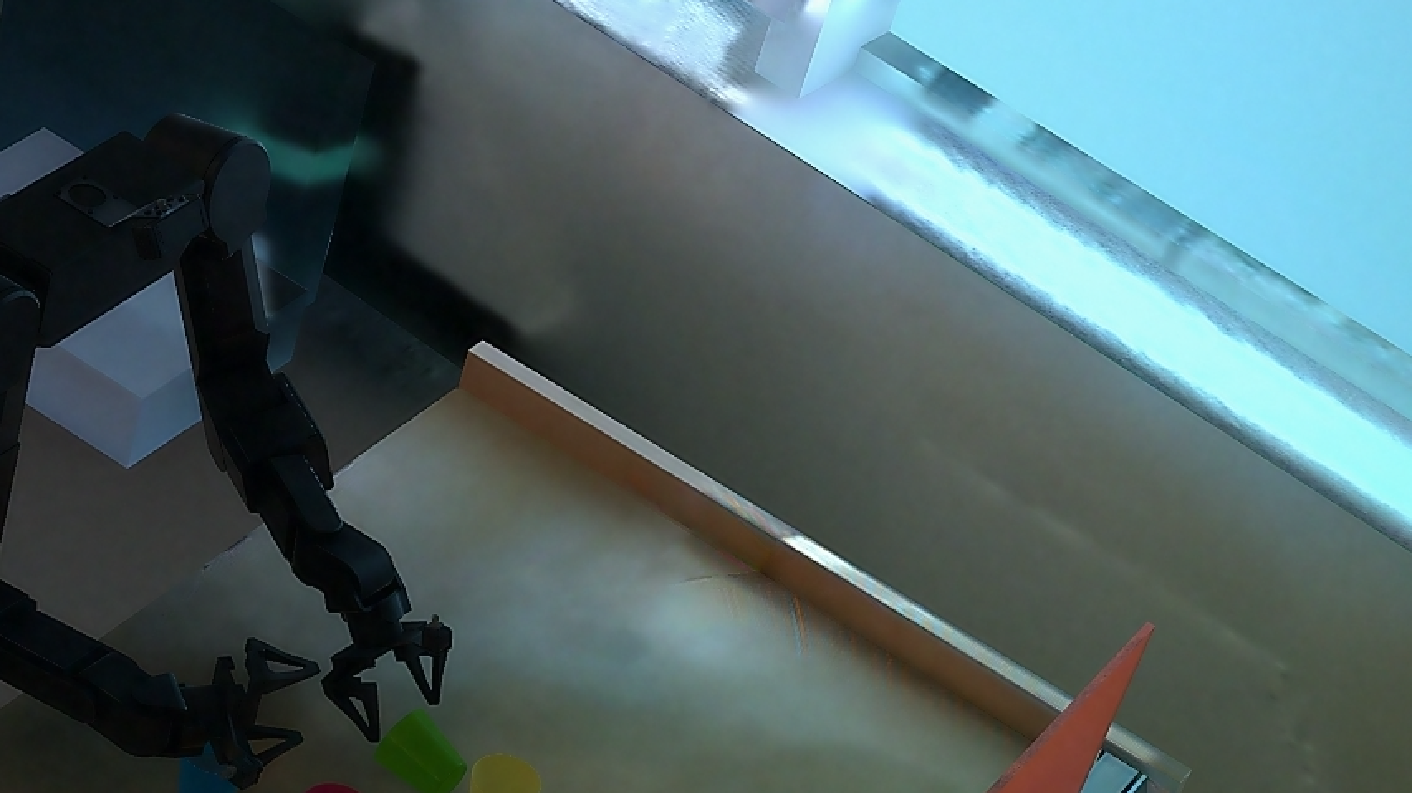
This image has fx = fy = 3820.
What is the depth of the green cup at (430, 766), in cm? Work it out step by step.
Real span ≈ 10.2 cm
Endpoints: (392, 728), (453, 789)
Span in the image = sqrt((453 - 392)^2 + (789 - 728)^2) = 86 px
Distance = focal length * real span / span in the image = 3820 * 10.2 / 86 = 453.1 cm
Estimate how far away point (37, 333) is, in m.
3.925
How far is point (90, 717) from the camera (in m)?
3.954
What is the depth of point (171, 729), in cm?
399.0
